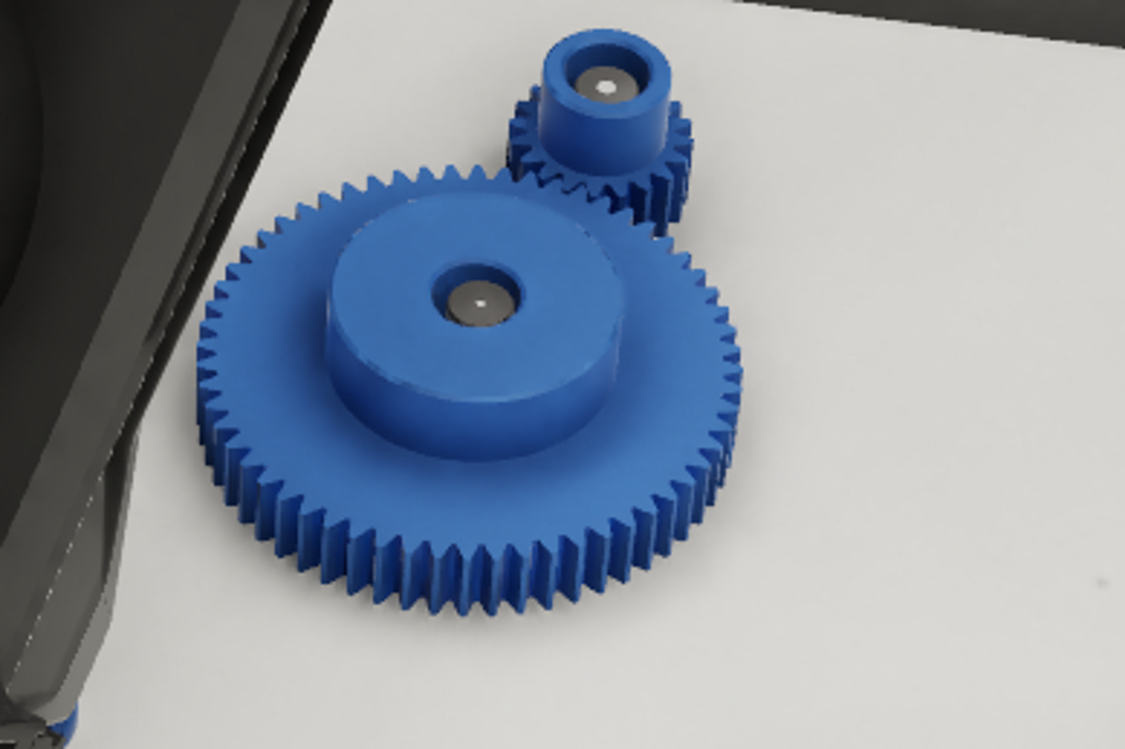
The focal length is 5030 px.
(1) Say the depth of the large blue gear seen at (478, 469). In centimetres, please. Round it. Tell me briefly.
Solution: The camera sees the large blue gear seen at (478, 469) at a depth of 57 cm.
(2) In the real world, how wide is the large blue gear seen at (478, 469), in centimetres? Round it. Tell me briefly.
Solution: The large blue gear seen at (478, 469) has a width of 6 cm.
